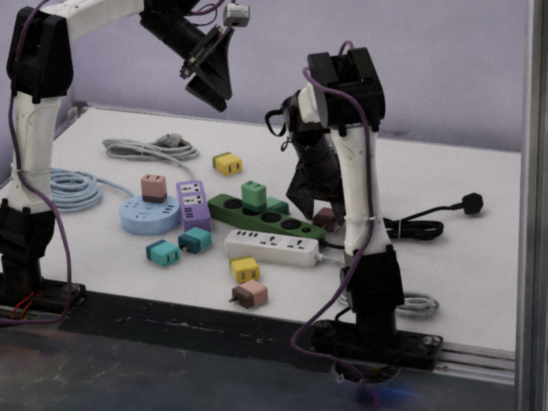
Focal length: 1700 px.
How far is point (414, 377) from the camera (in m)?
2.571
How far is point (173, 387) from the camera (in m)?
2.574
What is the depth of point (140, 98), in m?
3.552
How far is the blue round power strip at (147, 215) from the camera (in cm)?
303.8
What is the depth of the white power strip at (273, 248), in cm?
290.7
